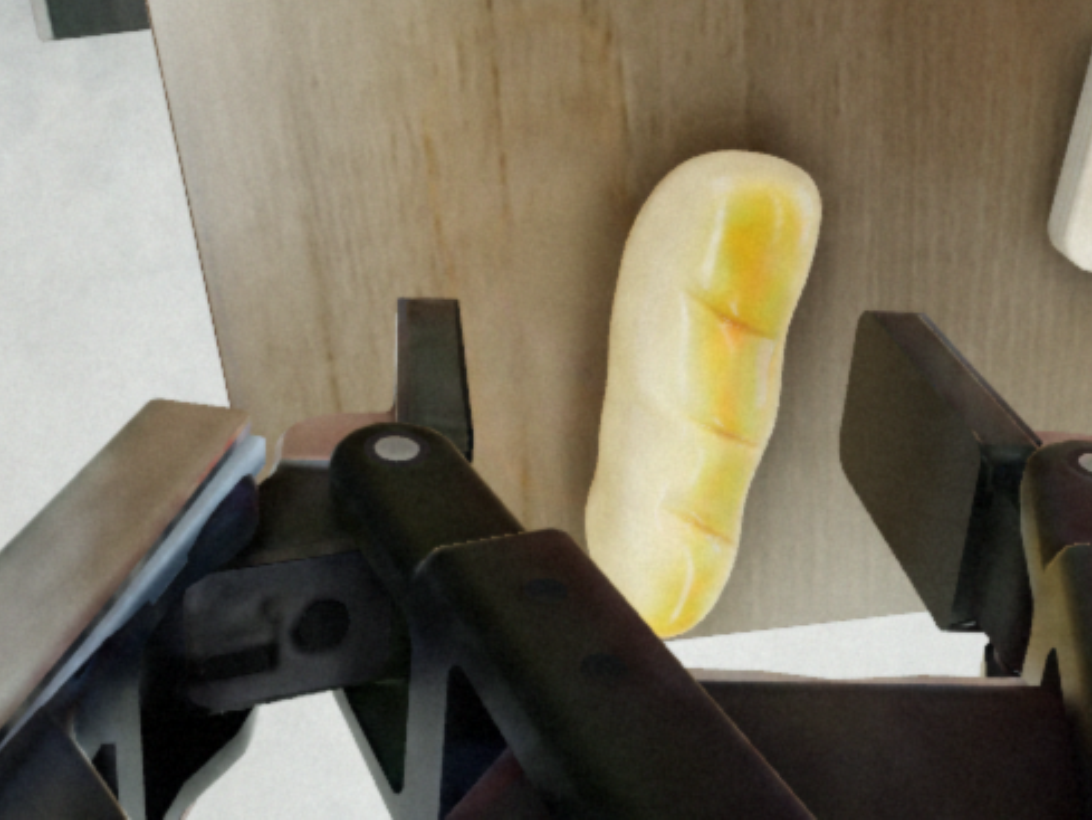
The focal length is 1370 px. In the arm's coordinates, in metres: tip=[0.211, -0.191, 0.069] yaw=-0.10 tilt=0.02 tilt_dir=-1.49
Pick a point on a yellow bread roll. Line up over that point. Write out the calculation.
Yellow bread roll: pixel (644, 508)
Going straight down, the gripper lands at: (562, 149)
Gap right in the picture ≈ 0.018 m
Gap up in the picture ≈ -0.063 m
Picture right, in the arm's axes = (cos(yaw), sin(yaw)) = (cos(-0.10), sin(-0.10)) = (0.995, -0.100)
Picture up, in the arm's axes = (-sin(yaw), cos(yaw)) = (0.100, 0.995)
Move = gap right × picture right + gap up × picture up = 0.018 × (0.995, -0.100) + (-0.063) × (0.100, 0.995) = (0.012, -0.064) m
New position = tip + move = (0.211, -0.191) + (0.012, -0.064) = (0.223, -0.255) m
Length of the move = √(0.012² + (-0.064)²) = 0.065 m
Lined up to begin with (within 0.02 m)? 0.065 ≥ 0.02, so no
